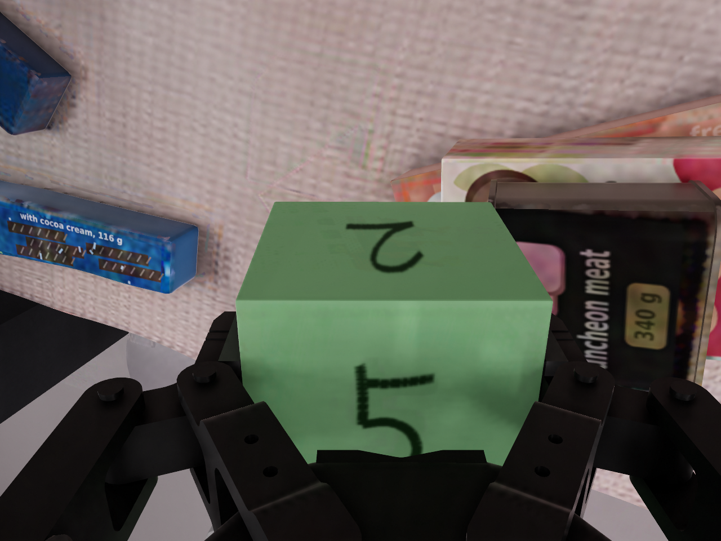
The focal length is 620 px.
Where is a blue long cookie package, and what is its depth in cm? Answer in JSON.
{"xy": [169, 252], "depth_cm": 45.0}
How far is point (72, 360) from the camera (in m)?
0.874
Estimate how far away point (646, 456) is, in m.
0.130
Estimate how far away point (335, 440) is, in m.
0.149
